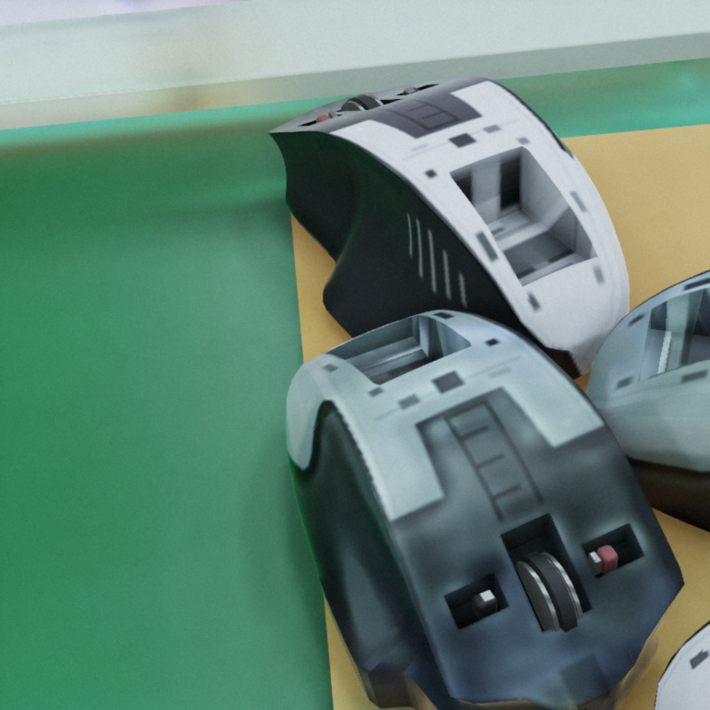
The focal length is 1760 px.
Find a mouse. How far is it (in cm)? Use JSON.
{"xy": [403, 479], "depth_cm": 35.9}
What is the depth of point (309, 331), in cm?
45.7
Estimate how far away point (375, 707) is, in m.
0.370
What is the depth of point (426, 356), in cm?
41.2
